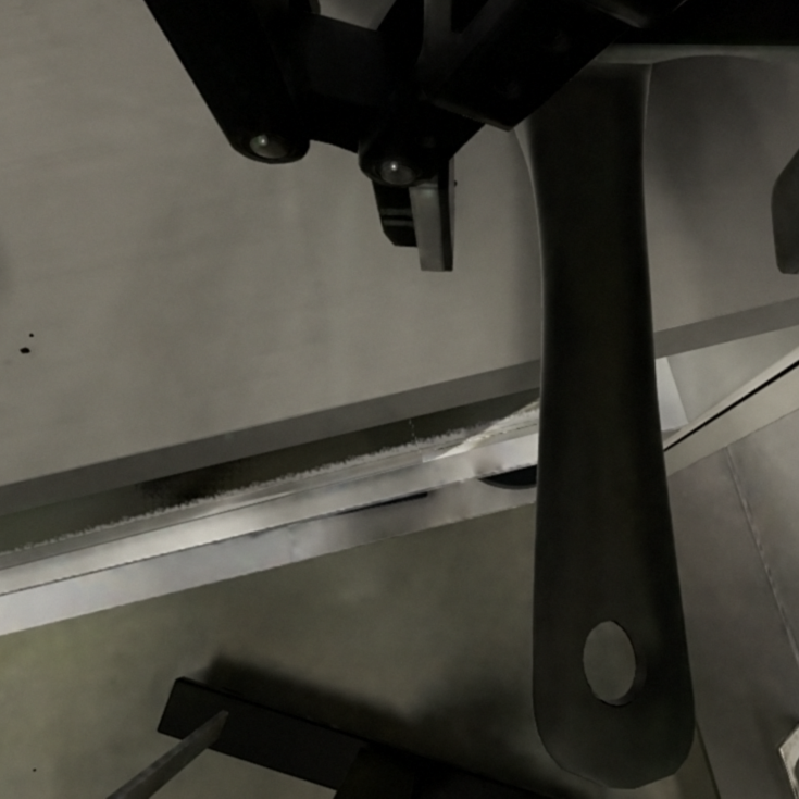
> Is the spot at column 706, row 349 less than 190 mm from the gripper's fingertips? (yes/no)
No
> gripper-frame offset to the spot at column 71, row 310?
159 mm left, 13 mm up and 75 mm forward
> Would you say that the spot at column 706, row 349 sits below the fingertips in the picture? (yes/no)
Yes
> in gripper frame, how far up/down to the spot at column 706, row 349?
106 mm up
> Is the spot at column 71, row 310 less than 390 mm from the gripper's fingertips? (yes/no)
Yes
